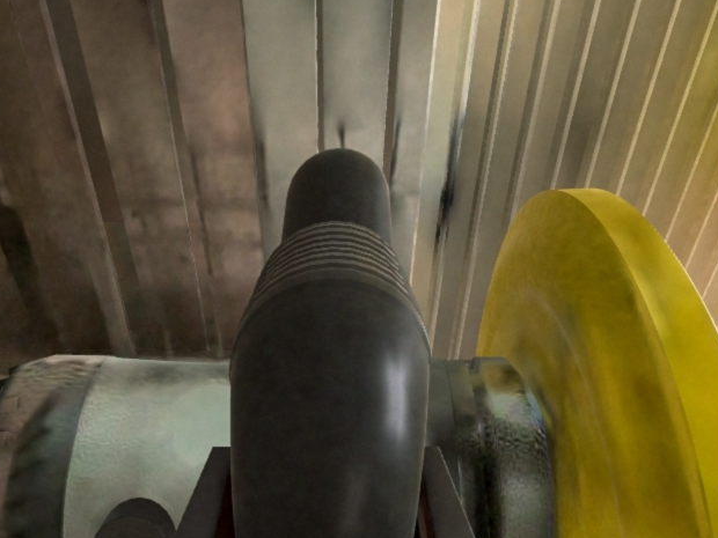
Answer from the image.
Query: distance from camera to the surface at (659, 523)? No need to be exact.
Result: 20 centimetres
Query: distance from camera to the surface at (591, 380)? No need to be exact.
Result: 25 centimetres
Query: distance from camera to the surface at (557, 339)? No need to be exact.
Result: 29 centimetres
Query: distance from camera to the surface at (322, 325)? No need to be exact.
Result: 12 centimetres
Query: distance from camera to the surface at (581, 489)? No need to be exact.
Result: 26 centimetres
